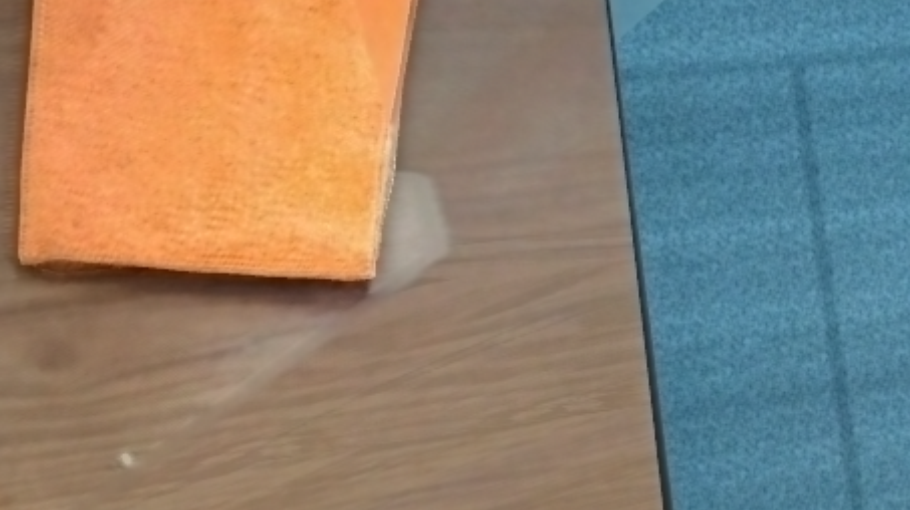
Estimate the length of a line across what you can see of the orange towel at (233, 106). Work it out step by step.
Actual size ≈ 15.2 cm
Edge pixels: (28, 83), (399, 125)
Size in pixels = √((399 − 28)² + (125 − 83)²) = 373 px
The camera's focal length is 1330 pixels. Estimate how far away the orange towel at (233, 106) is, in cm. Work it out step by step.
Depth = focal length × actual size / size in pixels = 1330 × 15.2 / 373 = 54.2 cm
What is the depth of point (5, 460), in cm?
53.9
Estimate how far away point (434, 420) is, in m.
0.579
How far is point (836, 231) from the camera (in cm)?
139.3
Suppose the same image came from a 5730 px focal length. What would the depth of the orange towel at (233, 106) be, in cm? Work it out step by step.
Depth = focal length × actual size / size in pixels = 5730 × 15.2 / 373 = 233.5 cm
